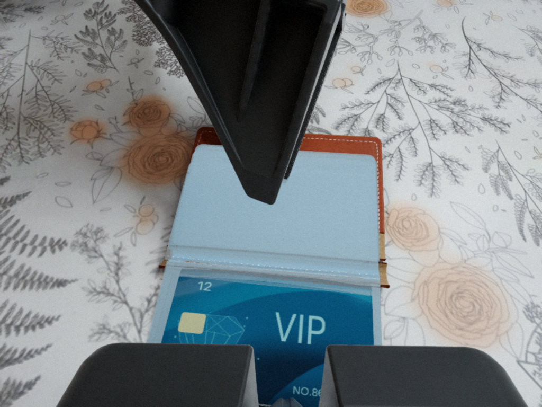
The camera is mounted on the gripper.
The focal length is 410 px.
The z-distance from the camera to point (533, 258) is 19 cm.
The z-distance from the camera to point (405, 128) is 25 cm.
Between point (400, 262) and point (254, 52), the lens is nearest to point (254, 52).
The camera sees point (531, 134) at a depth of 24 cm.
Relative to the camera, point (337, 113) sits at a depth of 26 cm.
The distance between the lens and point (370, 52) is 30 cm.
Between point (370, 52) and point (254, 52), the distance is 18 cm.
